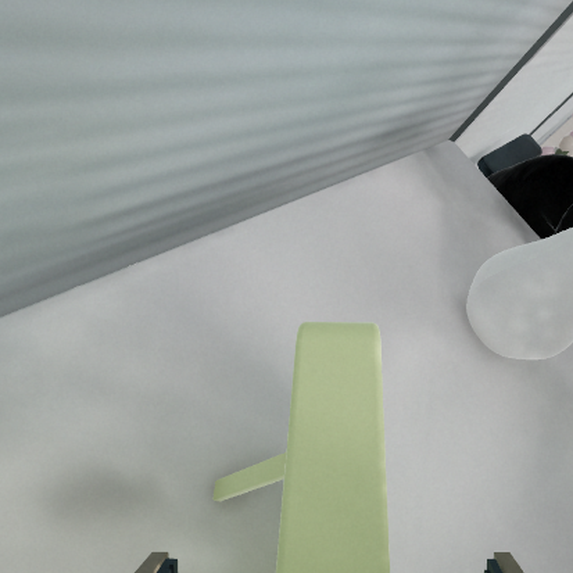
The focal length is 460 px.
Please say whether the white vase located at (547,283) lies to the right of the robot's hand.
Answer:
Yes.
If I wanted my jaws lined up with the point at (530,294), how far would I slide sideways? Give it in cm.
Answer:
I'd say 14.9 cm to the right.
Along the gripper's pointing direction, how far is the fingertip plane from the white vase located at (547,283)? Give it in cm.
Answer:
About 24.2 cm along the axis.
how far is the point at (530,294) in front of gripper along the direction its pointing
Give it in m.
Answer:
Approximately 0.247 m.
